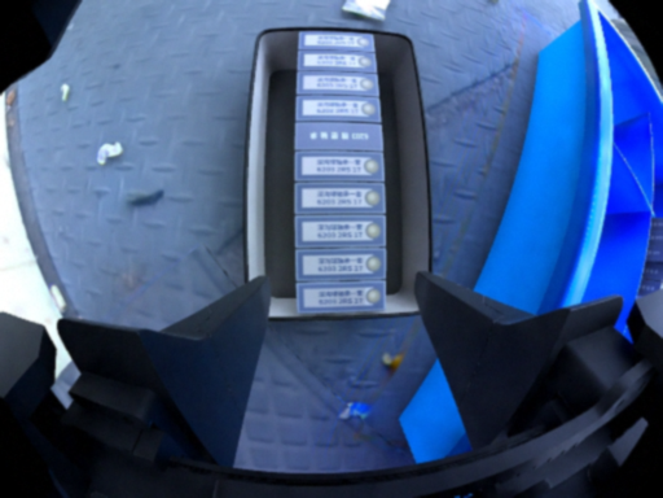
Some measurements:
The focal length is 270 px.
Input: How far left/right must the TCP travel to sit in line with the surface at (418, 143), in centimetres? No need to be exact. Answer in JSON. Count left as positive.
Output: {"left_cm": -5}
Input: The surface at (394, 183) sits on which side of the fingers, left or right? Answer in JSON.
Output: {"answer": "right"}
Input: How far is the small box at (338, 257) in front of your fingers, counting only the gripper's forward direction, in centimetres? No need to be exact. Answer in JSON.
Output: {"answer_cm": 2}
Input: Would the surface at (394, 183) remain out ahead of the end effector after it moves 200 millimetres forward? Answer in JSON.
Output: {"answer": false}
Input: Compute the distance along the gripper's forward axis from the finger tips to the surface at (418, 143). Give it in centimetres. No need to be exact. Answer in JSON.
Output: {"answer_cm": 5}
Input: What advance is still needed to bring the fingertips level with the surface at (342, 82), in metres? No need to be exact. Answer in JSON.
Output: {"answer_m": 0.06}
